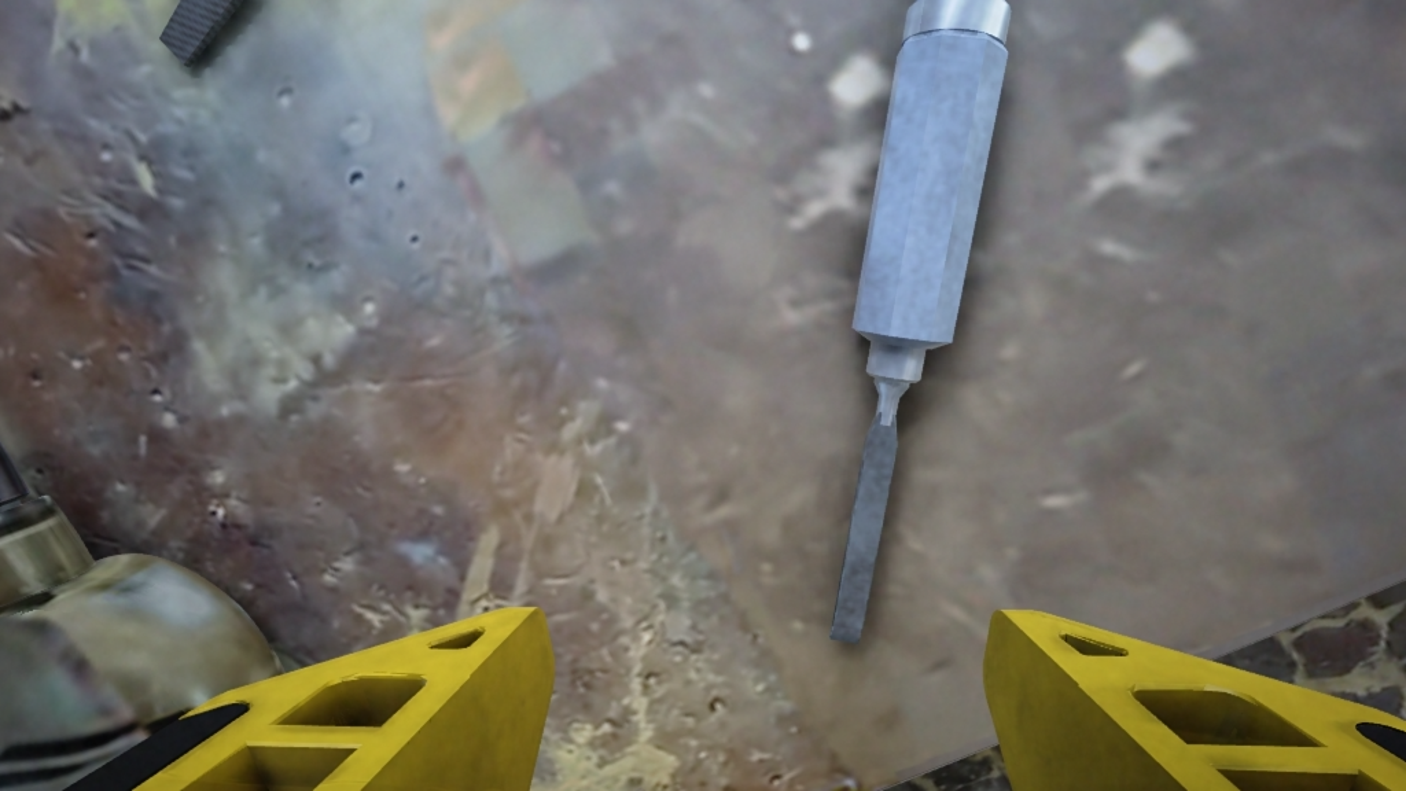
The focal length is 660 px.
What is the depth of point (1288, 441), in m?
0.218
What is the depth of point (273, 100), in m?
0.234
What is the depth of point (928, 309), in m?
0.194
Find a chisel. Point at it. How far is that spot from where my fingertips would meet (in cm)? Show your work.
Where the fingertips would meet: at (762, 639), depth ≈ 9.3 cm
Chisel: at (904, 251), depth ≈ 19.2 cm
Ahead = object depth − fingertip depth = 19.2 − 9.3 = 9.9 cm
Right of the fingertips ≈ 5.0 cm
Down from the fingertips ≈ -7.6 cm
Total distance = √(ahead² + right² + down²) = √(9.9² + 5.0² + (-7.6)²) = 13.4 cm
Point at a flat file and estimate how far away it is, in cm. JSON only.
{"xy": [191, 40], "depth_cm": 22.9}
